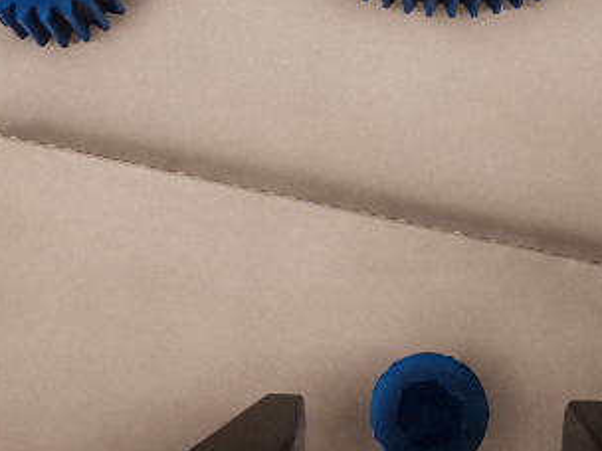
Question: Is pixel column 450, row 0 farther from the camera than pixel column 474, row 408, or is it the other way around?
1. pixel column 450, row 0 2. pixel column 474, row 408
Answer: 1. pixel column 450, row 0

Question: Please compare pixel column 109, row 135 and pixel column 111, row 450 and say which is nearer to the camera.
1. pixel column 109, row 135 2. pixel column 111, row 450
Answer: 2. pixel column 111, row 450

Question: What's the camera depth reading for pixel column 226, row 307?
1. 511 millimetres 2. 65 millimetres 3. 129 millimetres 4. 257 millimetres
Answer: 3. 129 millimetres

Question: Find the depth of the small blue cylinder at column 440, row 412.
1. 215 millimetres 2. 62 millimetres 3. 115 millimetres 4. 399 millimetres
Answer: 3. 115 millimetres

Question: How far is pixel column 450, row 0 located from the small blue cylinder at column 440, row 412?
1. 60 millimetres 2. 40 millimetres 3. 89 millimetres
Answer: 1. 60 millimetres

